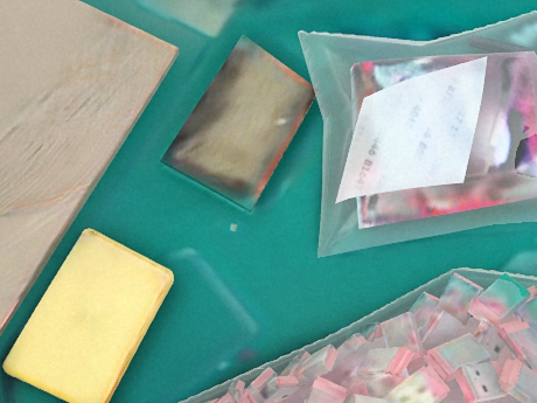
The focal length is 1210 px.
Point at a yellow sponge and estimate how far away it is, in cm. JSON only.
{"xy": [92, 279], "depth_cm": 45.7}
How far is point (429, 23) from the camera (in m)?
0.51
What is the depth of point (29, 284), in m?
0.46
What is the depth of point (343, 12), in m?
0.51
